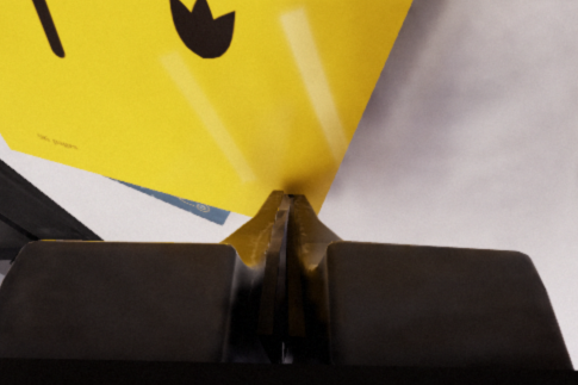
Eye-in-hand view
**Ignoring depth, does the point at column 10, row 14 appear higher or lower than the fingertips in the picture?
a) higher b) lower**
a) higher

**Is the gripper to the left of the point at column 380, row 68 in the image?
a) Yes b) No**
a) Yes

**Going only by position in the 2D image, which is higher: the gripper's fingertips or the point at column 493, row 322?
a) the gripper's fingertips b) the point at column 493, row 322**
a) the gripper's fingertips

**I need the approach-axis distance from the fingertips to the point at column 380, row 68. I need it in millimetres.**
6 mm.

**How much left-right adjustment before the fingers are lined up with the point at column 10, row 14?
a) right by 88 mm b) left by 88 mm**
b) left by 88 mm

